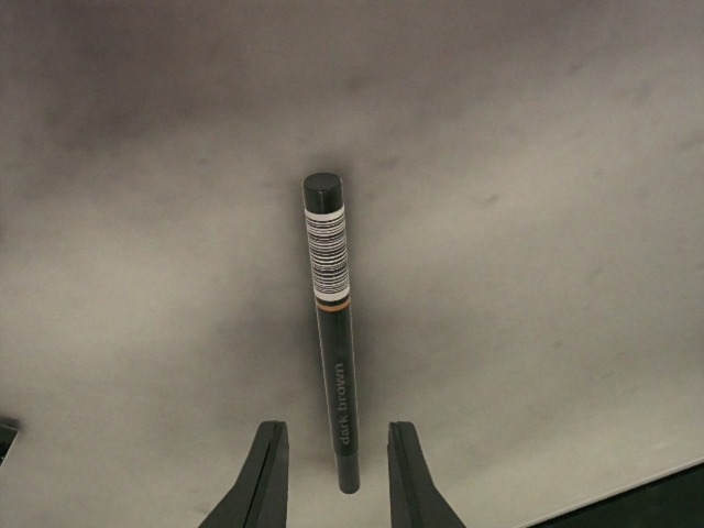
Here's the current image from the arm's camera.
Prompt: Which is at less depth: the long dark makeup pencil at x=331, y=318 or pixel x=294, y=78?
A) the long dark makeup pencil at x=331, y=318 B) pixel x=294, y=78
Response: B) pixel x=294, y=78

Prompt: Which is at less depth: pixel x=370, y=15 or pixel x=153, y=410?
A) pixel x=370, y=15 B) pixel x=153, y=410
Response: A) pixel x=370, y=15

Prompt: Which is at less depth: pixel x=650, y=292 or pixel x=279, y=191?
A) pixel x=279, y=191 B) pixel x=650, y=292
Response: A) pixel x=279, y=191

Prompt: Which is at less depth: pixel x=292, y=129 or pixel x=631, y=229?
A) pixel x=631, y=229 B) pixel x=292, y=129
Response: B) pixel x=292, y=129

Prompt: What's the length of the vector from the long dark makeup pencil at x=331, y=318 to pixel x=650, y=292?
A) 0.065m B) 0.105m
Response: B) 0.105m

